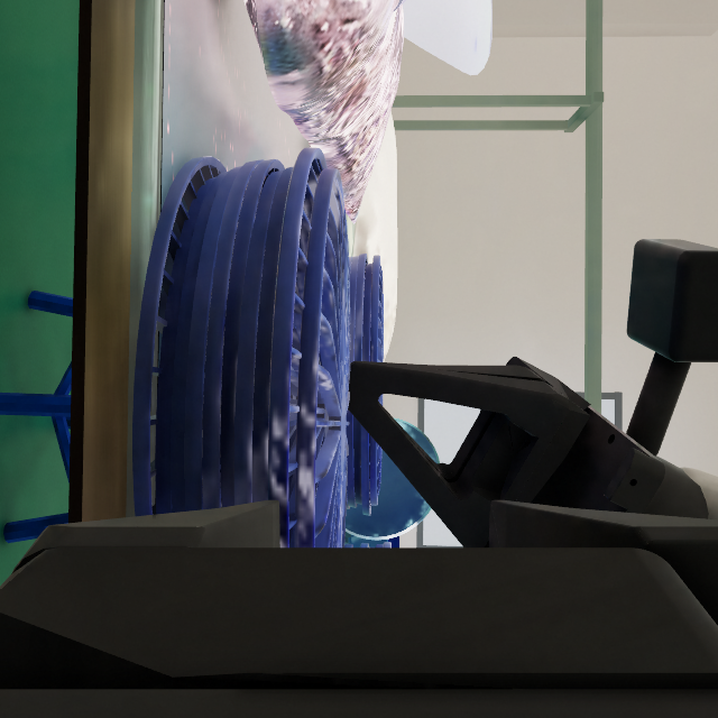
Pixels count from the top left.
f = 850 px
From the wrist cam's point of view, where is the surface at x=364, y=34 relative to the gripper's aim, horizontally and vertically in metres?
left: 0.00 / up: 0.12
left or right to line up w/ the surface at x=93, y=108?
left
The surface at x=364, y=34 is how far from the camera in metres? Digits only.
0.31
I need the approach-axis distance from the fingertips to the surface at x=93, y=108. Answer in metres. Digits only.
0.06
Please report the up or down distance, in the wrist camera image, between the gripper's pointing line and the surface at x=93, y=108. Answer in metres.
up: 0.08
